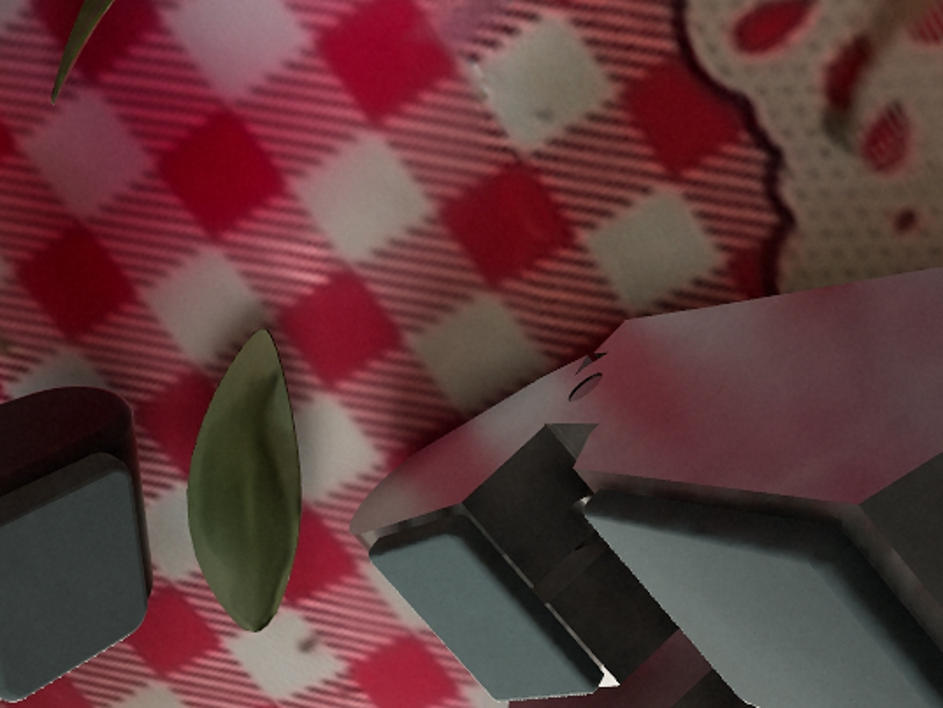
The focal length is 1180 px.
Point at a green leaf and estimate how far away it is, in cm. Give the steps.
Pixel: (237, 469)
Edge pixels: (187, 480), (302, 480)
Size in pixels = 302 - 187 = 115 px
Physical size ~ 1.3 cm
Distance from the camera = focal length * physical size / size in pixels = 1180 * 1.3 / 115 = 13.3 cm
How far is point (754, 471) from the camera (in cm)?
7.4
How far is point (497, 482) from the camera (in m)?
0.112
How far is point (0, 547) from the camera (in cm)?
11.2
